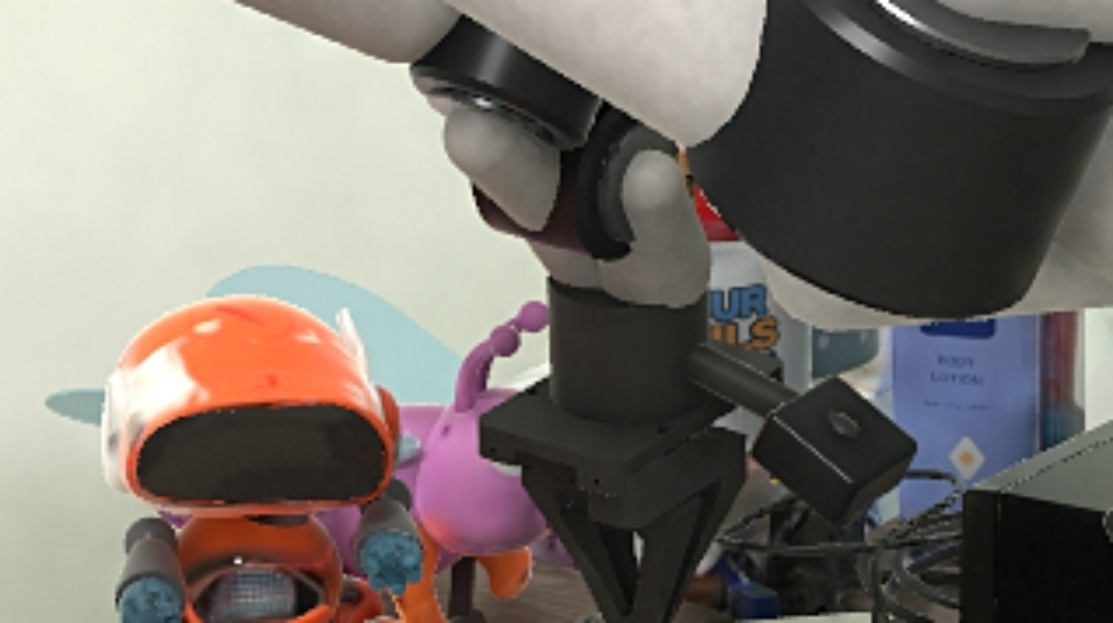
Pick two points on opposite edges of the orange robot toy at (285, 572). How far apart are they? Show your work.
Actual size ≈ 10.3 cm
Opposite edges: (119, 572), (423, 572)
Apparent size = 423 − 119 = 304 px
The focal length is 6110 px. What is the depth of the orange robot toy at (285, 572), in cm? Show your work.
Distance = focal length × actual size ÷ apparent size = 6110 × 10.3 ÷ 304 = 207.0 cm
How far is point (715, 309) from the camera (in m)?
2.30
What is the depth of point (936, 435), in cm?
234.9
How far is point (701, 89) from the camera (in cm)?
139.4
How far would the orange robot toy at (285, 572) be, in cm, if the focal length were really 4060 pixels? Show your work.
Distance = focal length × actual size ÷ apparent size = 4060 × 10.3 ÷ 304 = 137.6 cm
